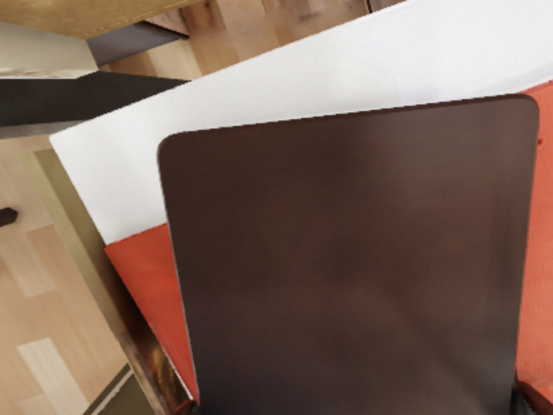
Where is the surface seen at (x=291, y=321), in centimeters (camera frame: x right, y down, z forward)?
(0.6, 2.5, 7.9)

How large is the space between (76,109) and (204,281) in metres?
0.340

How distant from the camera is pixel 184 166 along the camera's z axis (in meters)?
0.073

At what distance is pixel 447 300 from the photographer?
68 mm

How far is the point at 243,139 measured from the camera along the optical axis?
6.8 centimetres

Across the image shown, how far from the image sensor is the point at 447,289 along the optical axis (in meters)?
0.068

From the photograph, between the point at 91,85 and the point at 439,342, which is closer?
the point at 439,342

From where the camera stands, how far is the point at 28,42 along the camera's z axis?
0.166m

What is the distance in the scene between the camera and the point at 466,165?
0.058 meters

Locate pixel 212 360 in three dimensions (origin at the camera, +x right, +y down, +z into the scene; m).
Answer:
(-0.012, 0.035, 0.088)

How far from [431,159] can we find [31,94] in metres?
0.353

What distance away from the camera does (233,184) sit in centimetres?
7.1

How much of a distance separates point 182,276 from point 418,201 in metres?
0.054

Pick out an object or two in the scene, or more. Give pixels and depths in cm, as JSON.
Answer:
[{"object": "phone", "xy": [354, 327], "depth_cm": 7.6}]

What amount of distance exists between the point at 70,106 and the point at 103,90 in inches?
2.08

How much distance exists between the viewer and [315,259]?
0.073 m
